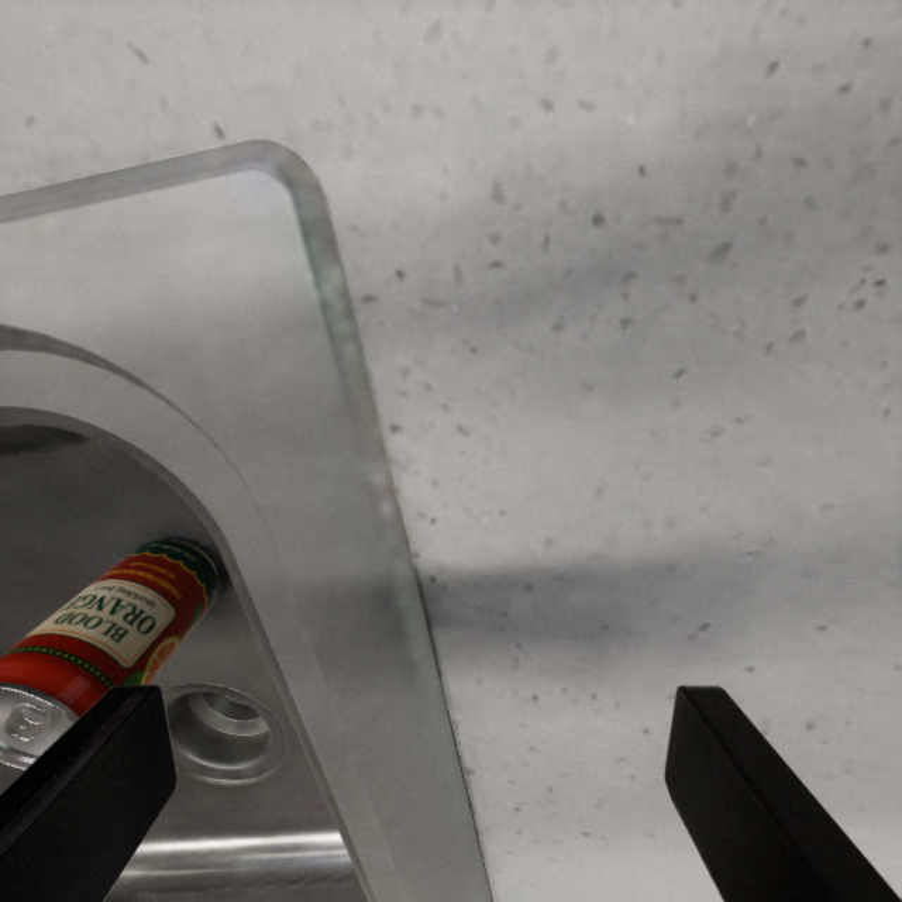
**Question:** How far the fingers are from the spot at 555,354?
**Answer:** about 71 mm

**Question:** How far should the fingers shift up or down, in the wrist frame, to be in line with the spot at 251,28?
**Answer:** up by 117 mm

**Question:** What is the depth value of the spot at 288,808?
**Answer:** about 350 mm

**Question:** The spot at 251,28: still ahead of the fingertips after they advance 30 mm in the direction they face?
**Answer:** no

**Question:** The spot at 288,808 sits on which side of the fingers, left or right?
**Answer:** left

**Question:** Along the gripper frame's vertical axis, how far is the spot at 288,808 from where the gripper points?
**Answer:** down by 312 mm

